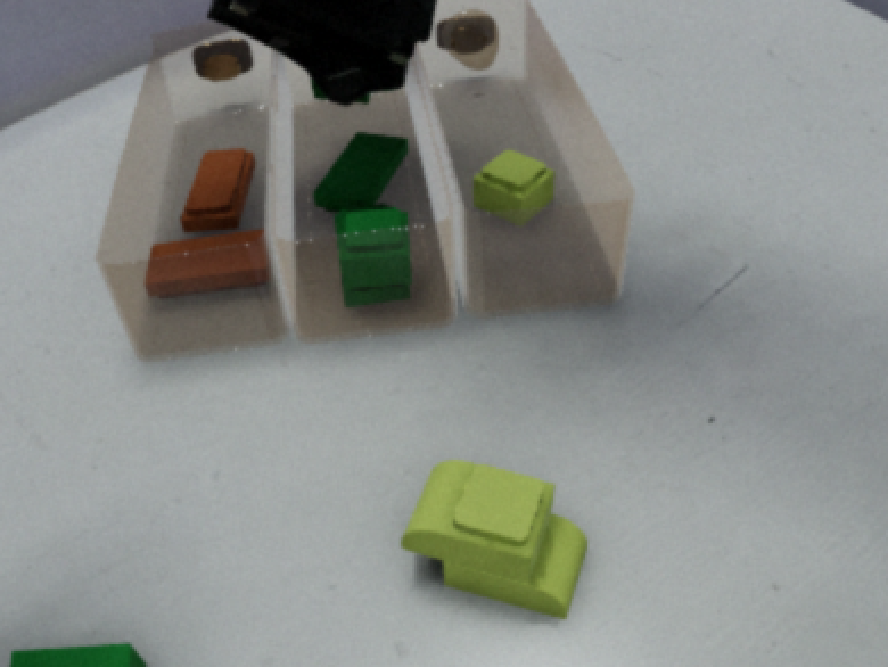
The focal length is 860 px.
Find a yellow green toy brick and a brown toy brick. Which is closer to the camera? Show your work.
Yellow green toy brick: at (467, 513), depth ≈ 29.2 cm
Brown toy brick: at (217, 171), depth ≈ 47.5 cm
Compare the depths: 29.2 < 47.5
Answer: yellow green toy brick
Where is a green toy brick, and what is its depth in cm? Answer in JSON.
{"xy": [342, 185], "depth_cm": 45.7}
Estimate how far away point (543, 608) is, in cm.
30.9
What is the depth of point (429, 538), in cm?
29.9
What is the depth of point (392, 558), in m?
0.332
